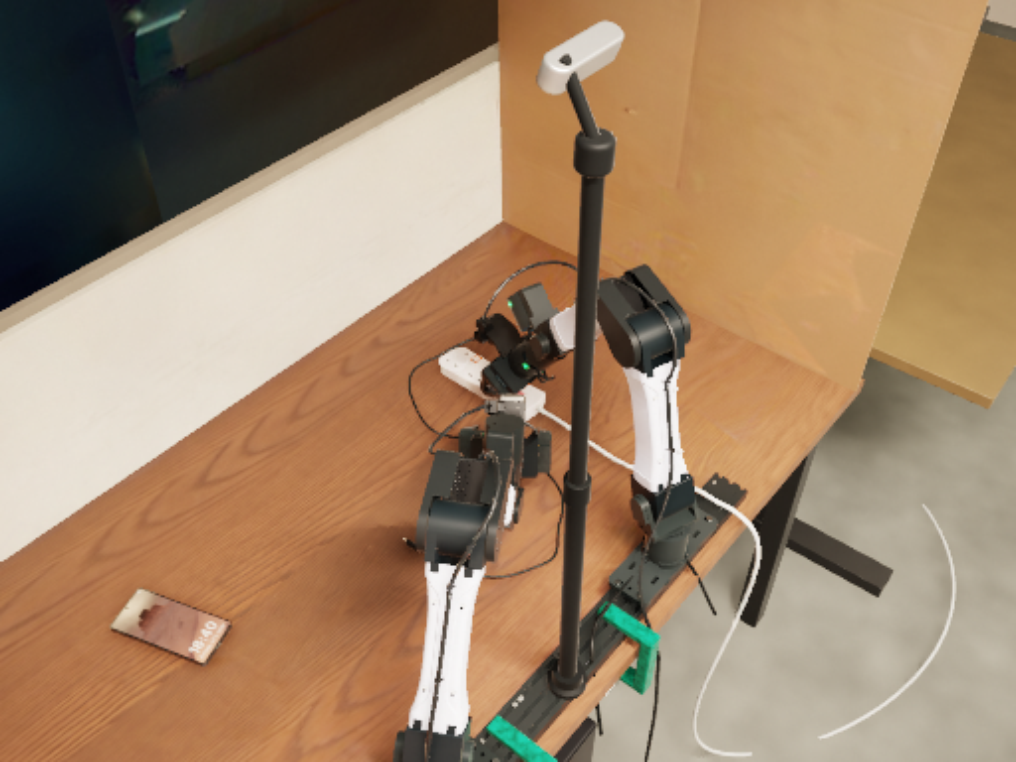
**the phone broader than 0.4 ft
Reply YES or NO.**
NO

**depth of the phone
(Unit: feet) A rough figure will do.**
5

